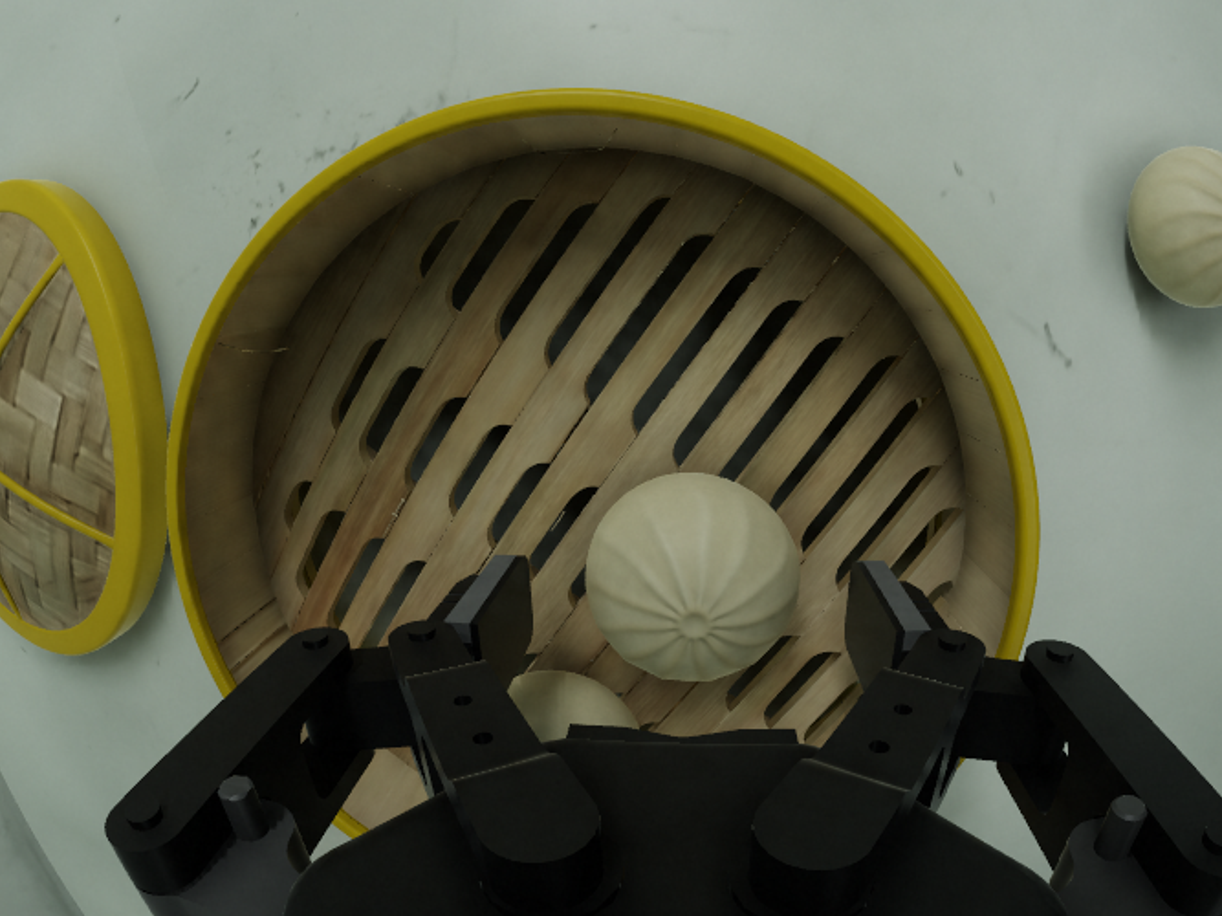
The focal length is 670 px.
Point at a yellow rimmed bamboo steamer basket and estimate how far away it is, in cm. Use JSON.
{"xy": [231, 453], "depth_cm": 16.2}
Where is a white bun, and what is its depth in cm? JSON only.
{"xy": [680, 610], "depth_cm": 13.7}
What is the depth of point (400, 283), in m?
0.161
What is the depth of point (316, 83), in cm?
17.2
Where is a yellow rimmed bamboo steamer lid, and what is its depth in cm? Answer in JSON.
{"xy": [13, 378], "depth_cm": 16.8}
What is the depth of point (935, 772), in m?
0.083
